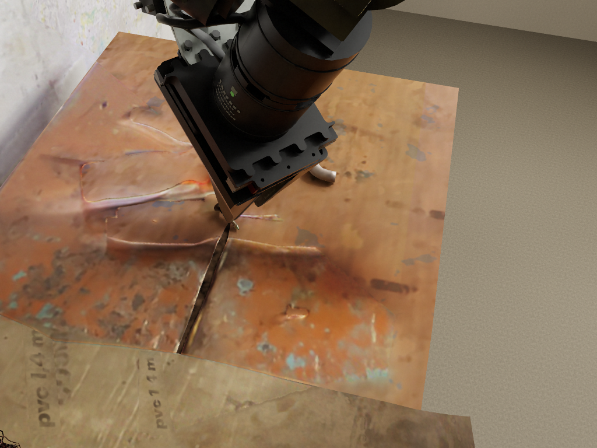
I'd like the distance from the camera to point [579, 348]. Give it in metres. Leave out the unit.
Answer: 1.38
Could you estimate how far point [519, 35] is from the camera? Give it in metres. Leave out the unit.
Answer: 2.24
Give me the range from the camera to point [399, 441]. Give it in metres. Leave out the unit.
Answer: 0.40
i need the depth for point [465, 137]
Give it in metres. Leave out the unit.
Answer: 1.84
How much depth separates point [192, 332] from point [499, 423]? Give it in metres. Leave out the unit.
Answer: 0.80
